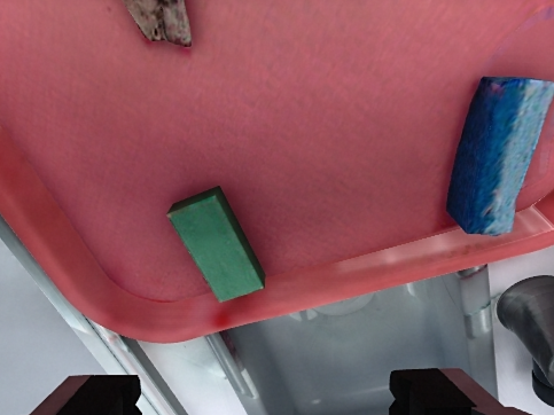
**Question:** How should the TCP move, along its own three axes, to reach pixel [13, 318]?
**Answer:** 18.8 cm to the left, 4.9 cm down and 19.0 cm forward

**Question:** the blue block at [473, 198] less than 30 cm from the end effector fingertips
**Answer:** yes

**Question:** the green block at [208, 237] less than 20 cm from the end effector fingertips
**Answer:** yes

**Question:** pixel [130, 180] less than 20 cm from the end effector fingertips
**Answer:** yes

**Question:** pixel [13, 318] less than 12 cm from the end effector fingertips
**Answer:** no

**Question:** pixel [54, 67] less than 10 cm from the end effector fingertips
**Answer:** no

